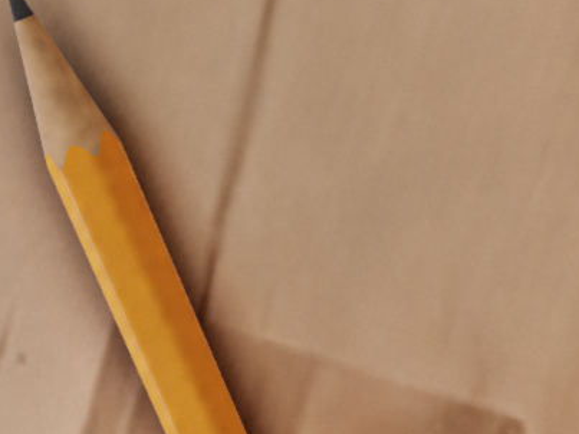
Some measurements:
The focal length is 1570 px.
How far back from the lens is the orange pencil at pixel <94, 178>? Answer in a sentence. The distance between the lens and the orange pencil at pixel <94, 178> is 14.9 cm.
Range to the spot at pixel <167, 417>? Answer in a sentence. From the viewpoint of this photo, the spot at pixel <167, 417> is 15.5 cm away.
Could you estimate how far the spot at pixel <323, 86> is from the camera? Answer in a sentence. The depth of the spot at pixel <323, 86> is 15.4 cm.
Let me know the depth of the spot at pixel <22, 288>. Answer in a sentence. From the viewpoint of this photo, the spot at pixel <22, 288> is 16.0 cm away.
